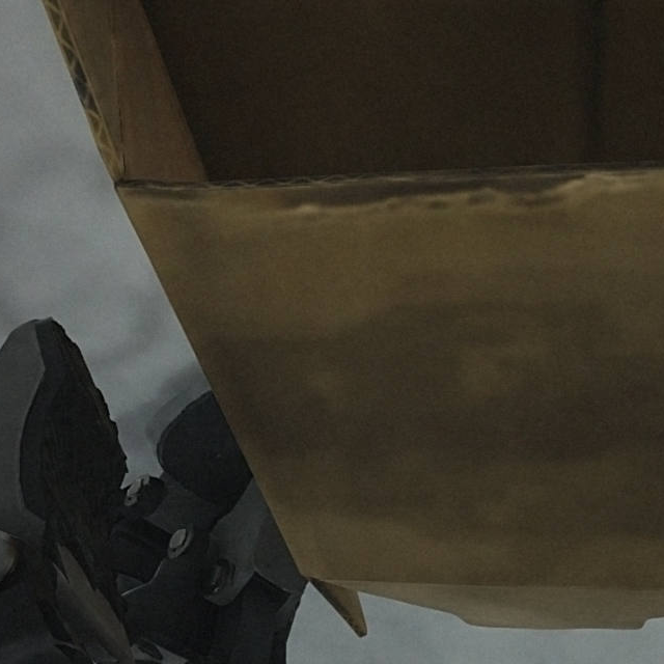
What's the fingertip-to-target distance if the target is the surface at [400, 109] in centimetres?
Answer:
The fingertips are 4.3 centimetres from the surface at [400, 109].
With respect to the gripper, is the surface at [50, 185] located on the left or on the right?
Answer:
It's left for the surface at [50, 185].
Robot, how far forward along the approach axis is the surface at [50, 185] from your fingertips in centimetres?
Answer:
About 4.7 centimetres, forward only.
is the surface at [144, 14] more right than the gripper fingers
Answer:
No
